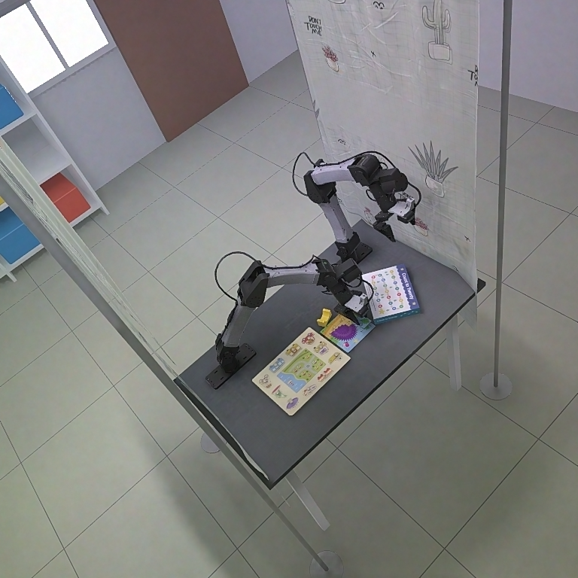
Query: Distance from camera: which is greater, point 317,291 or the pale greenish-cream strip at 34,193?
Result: point 317,291
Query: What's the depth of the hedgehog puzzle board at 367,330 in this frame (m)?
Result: 1.93 m
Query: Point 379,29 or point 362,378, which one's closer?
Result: point 379,29
